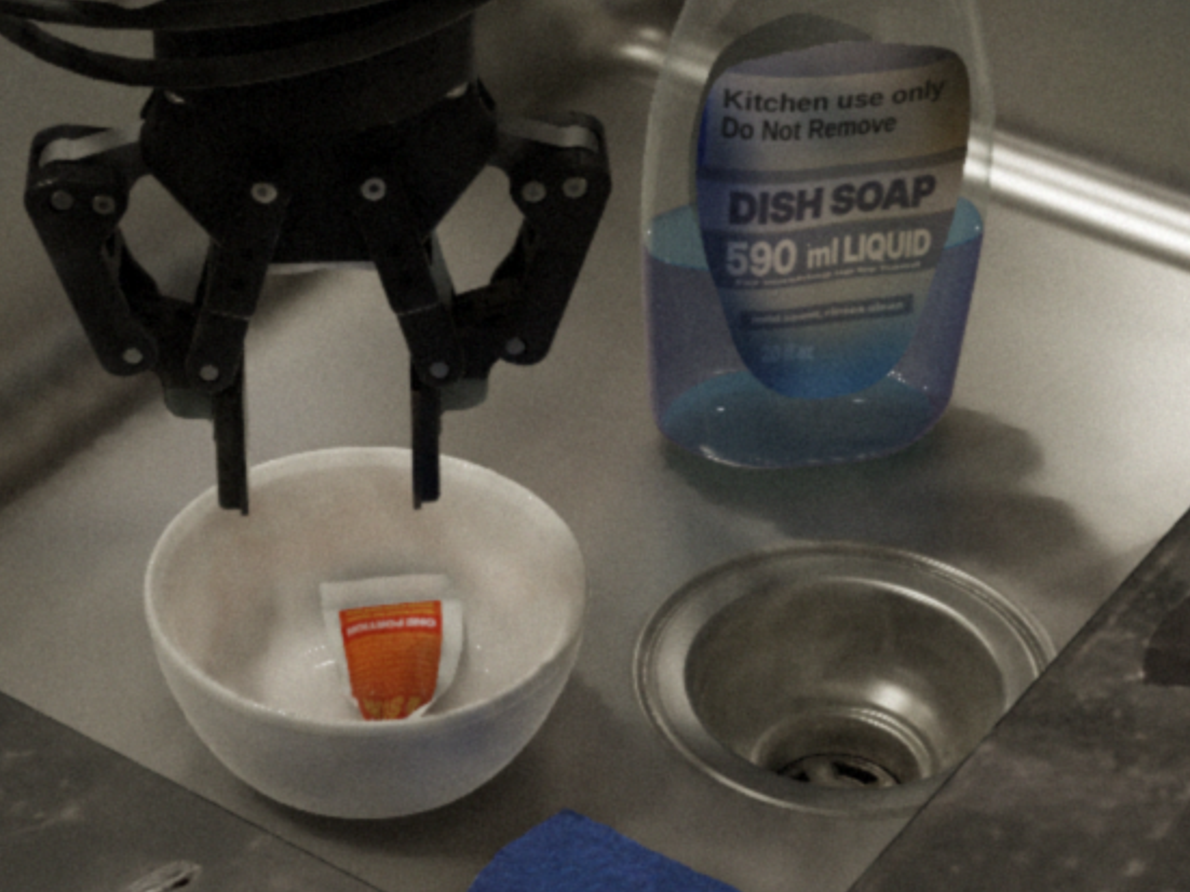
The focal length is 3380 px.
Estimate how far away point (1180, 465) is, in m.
1.030
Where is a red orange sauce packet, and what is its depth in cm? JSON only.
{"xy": [400, 661], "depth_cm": 92.9}
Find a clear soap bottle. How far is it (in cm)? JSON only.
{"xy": [785, 236], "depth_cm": 98.1}
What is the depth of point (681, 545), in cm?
99.8
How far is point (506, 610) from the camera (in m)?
0.941
